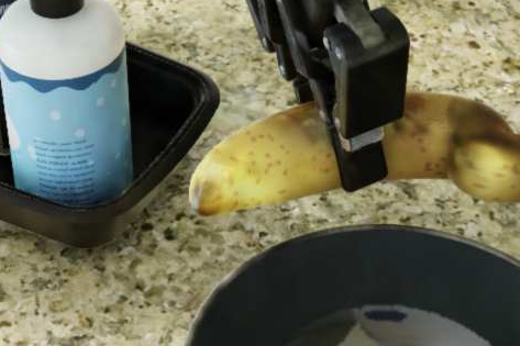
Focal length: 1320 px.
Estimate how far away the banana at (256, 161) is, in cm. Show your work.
True size ≈ 6.2 cm
Edge pixels: (191, 178), (330, 143)
Size in pixels = √((330 − 191)² + (178 − 143)²) = 143 px
Depth = focal length × true size ÷ size in pixels = 1320 × 6.2 ÷ 143 = 57.2 cm
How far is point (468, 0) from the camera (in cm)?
89.2
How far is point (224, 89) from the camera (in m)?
0.825
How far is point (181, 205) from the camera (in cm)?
74.2
